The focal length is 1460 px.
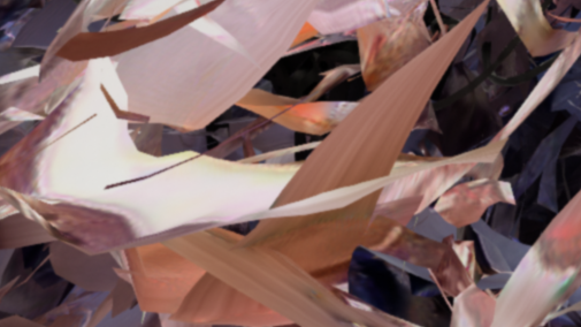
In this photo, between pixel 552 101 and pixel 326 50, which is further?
pixel 552 101

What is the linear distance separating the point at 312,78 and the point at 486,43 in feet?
0.551

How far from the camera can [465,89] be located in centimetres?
81.5

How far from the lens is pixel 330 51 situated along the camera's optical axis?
33.46 inches

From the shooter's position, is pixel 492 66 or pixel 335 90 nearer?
pixel 492 66

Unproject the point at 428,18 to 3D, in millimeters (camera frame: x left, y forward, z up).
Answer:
(-95, 1004, 99)

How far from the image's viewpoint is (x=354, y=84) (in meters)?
0.858

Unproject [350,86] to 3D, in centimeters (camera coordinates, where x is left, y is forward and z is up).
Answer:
(-3.5, 85.2, 4.5)

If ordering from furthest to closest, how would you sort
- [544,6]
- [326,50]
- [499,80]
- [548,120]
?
[548,120], [499,80], [326,50], [544,6]

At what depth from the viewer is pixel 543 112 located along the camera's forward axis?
1167 mm

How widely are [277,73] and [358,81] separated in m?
0.048

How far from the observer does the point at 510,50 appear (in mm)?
787

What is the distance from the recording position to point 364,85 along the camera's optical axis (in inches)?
34.43

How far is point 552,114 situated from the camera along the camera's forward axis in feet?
3.756

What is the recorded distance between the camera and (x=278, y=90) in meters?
0.875

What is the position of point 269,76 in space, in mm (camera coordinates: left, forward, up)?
(12, 872, 52)

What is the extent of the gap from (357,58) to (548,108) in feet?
1.196

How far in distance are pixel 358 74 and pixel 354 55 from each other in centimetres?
1.5

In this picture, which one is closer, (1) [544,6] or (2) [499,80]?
(1) [544,6]

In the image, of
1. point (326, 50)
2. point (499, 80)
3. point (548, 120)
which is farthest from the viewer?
point (548, 120)

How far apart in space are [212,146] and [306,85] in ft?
0.296

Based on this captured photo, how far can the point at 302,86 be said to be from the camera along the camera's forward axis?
88.0 centimetres

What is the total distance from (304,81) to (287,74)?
16 mm
